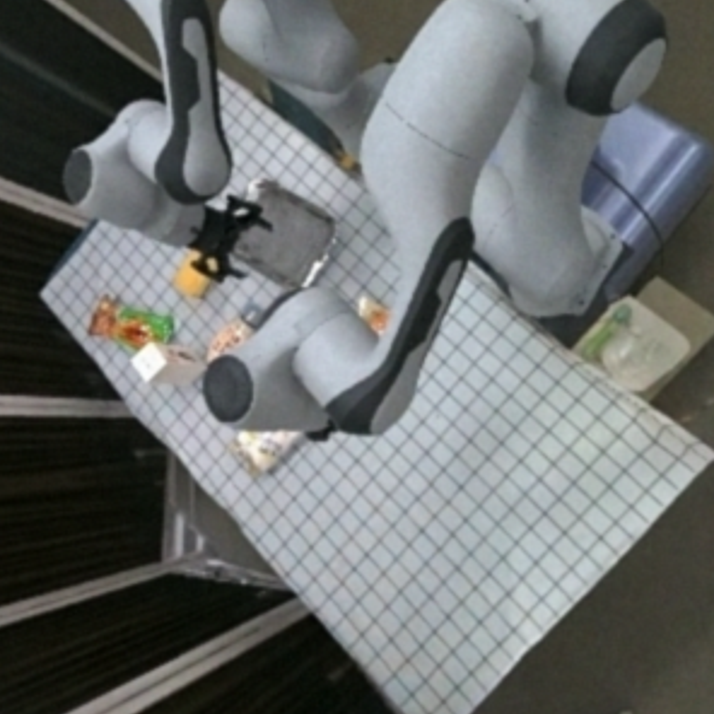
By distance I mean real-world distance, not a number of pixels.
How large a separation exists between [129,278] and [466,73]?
125.7 cm

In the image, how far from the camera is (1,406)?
5.709 ft

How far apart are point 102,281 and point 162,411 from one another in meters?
0.37

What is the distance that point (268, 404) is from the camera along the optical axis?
66.1cm

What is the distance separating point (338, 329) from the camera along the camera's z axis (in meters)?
0.66

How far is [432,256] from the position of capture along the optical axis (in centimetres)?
55.6

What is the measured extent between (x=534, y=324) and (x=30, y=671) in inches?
48.54

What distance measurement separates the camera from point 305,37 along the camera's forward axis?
952 mm

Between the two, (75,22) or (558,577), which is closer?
(558,577)

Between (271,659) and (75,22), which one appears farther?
(75,22)

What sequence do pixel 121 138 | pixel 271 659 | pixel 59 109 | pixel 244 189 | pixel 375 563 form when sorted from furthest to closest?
pixel 59 109 > pixel 271 659 > pixel 244 189 > pixel 375 563 > pixel 121 138

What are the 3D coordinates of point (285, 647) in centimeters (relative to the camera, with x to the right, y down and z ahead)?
(-17.6, 76.3, 171.3)

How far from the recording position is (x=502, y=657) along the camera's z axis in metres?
1.12

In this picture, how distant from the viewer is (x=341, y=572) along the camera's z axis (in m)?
1.27

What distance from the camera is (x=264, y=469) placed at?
1331mm

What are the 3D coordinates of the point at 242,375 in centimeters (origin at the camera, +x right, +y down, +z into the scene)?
(-10.9, 1.8, 64.6)

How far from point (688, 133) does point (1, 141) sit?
1780 millimetres

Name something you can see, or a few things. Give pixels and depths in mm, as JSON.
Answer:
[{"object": "white carton box", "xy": [148, 360], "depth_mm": 1363}]
